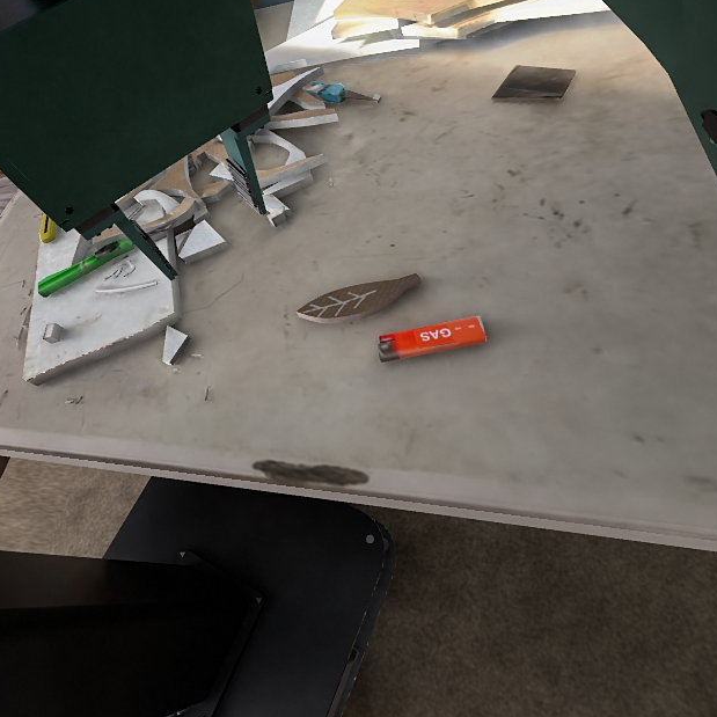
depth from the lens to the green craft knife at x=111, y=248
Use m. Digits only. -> 0.477
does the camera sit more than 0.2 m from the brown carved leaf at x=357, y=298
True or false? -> True
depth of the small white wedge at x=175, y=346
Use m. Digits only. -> 0.416
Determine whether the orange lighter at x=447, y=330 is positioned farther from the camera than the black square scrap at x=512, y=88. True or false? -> False
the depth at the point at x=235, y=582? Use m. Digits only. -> 0.676
